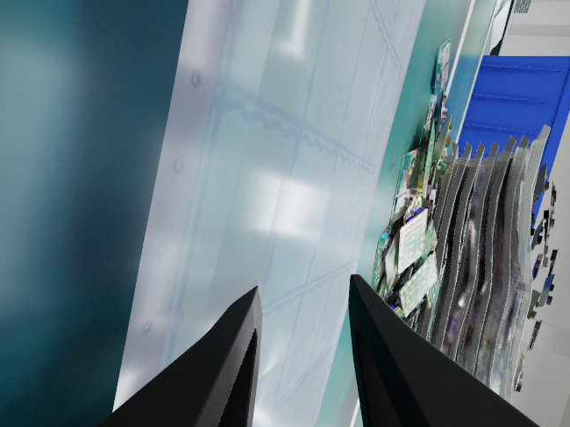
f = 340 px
how far is the stacked tray at [522, 266] from the green circuit board at [413, 294] in real life about 166 millimetres
How much distance separates the camera from the point at [16, 348]? about 56 millimetres
How far does the camera sit from the stacked tray at [522, 266]? about 413 millimetres
The green circuit board at [413, 294] or the point at [94, 389]: which one is nearer the camera? the point at [94, 389]
How far back from the point at [315, 426] is the point at [413, 165] along the optical axis? about 46 millimetres
